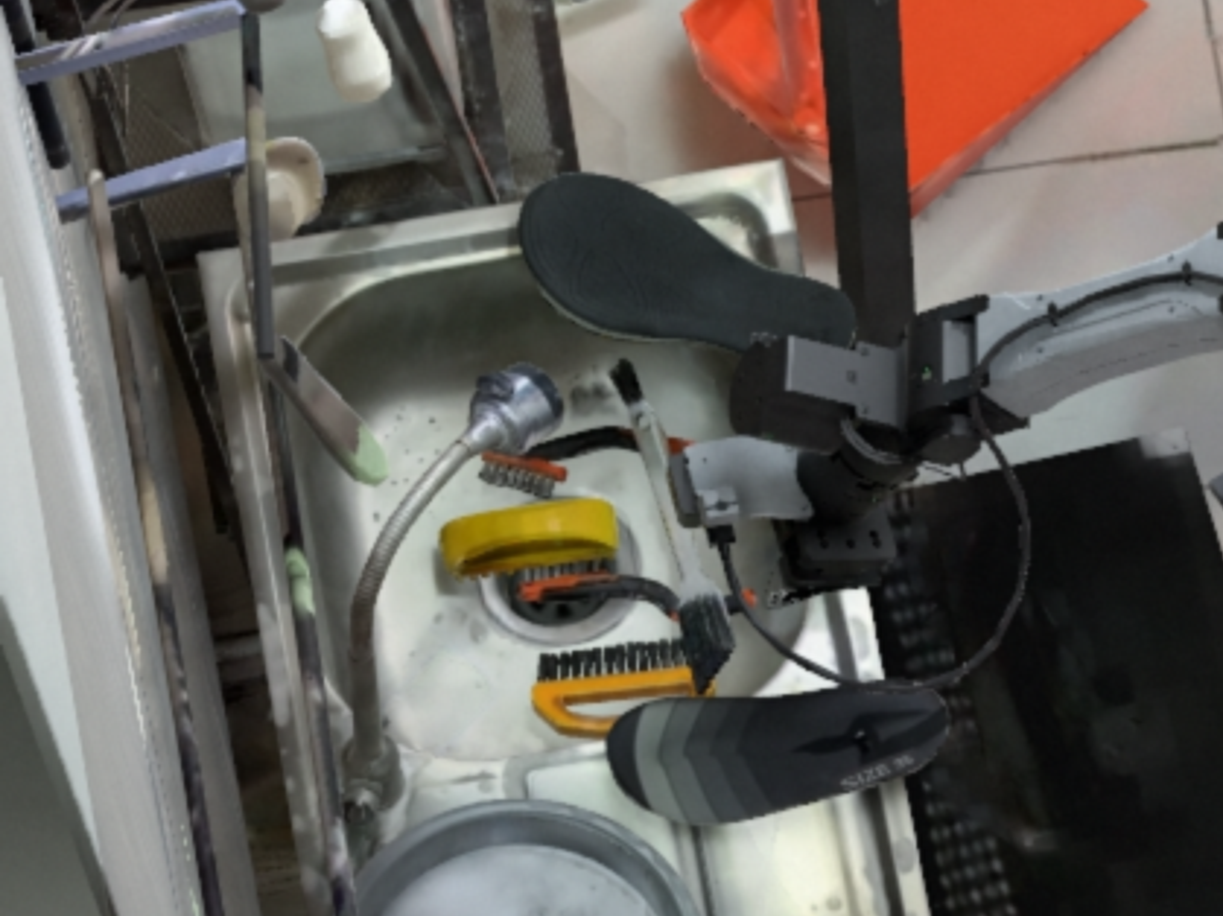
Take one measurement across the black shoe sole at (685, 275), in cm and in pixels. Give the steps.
True span ≈ 8.6 cm
Edge pixels: (651, 344), (708, 230)
Span in pixels = √((708 - 651)² + (344 - 230)²) = 127 px
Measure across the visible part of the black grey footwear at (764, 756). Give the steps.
True span ≈ 20.9 cm
Edge pixels: (610, 767), (942, 744)
Span in pixels = √((942 - 610)² + (767 - 744)²) = 333 px
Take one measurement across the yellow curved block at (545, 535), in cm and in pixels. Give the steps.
True span ≈ 11.4 cm
Edge pixels: (440, 551), (615, 525)
Span in pixels = √((615 - 440)² + (551 - 525)²) = 177 px
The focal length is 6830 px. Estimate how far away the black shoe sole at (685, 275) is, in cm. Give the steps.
Depth = focal length × true span / span in pixels = 6830 × 8.6 / 127 = 462.5 cm
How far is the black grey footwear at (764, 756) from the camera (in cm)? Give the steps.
Depth = focal length × true span / span in pixels = 6830 × 20.9 / 333 = 428.7 cm
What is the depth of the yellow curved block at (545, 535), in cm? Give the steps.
Depth = focal length × true span / span in pixels = 6830 × 11.4 / 177 = 439.9 cm
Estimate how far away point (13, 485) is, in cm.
318.2
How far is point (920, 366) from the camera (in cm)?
404.3
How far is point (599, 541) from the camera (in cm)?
443.5
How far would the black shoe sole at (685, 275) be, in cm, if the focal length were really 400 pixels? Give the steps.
Depth = focal length × true span / span in pixels = 400 × 8.6 / 127 = 27.1 cm
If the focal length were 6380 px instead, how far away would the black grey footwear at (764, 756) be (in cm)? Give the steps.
Depth = focal length × true span / span in pixels = 6380 × 20.9 / 333 = 400.4 cm
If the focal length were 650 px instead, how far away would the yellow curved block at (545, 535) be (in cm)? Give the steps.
Depth = focal length × true span / span in pixels = 650 × 11.4 / 177 = 41.9 cm
